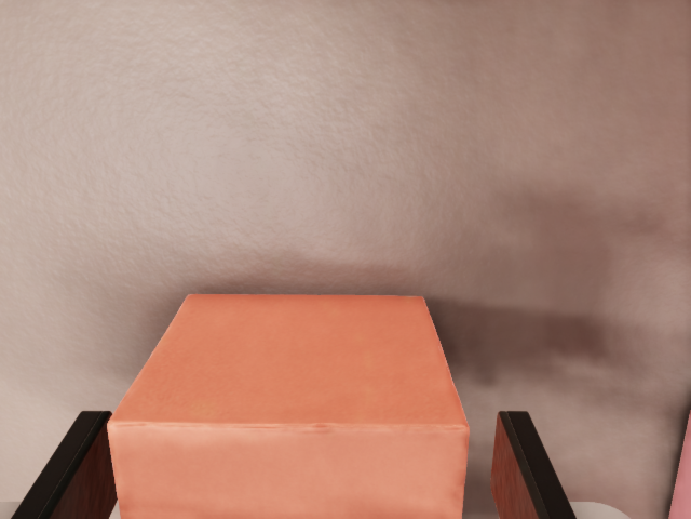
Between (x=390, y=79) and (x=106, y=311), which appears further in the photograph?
(x=106, y=311)

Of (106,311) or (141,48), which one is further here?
(106,311)

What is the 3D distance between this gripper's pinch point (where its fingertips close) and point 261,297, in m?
0.032

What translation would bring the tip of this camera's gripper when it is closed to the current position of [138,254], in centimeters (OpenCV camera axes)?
(-4.4, -4.0, 0.6)

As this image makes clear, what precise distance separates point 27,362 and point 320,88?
0.109m

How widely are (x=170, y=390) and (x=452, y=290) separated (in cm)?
7.8

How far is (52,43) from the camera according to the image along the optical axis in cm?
14.7

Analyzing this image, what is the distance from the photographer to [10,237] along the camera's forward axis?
16.3 cm

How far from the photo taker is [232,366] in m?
0.132

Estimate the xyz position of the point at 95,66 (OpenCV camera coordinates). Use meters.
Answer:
(-0.058, -0.045, 0.149)

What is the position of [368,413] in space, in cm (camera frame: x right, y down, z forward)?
(0.4, 2.8, 11.5)

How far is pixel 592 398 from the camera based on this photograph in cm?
17.8

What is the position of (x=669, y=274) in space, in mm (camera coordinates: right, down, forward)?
(84, 4, 166)

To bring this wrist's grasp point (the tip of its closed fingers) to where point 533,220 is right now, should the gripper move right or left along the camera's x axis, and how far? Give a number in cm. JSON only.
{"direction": "right", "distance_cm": 5.6}

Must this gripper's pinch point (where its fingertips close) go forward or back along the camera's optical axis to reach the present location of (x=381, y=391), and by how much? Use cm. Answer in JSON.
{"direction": "back", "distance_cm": 3.6}

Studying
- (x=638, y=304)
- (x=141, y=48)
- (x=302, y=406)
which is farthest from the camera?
(x=638, y=304)

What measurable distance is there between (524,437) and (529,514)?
0.71 inches

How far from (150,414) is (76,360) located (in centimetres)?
7.2

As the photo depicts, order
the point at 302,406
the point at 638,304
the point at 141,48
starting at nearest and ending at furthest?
the point at 302,406, the point at 141,48, the point at 638,304

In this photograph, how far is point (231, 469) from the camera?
0.375ft

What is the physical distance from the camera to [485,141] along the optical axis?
15.4 centimetres

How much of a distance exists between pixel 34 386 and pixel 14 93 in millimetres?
79

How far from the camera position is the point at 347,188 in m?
0.158

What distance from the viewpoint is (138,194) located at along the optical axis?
0.521 ft

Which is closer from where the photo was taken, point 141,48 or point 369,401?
point 369,401

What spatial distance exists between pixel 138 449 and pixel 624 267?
4.88 inches

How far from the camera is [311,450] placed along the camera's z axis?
11.3 cm
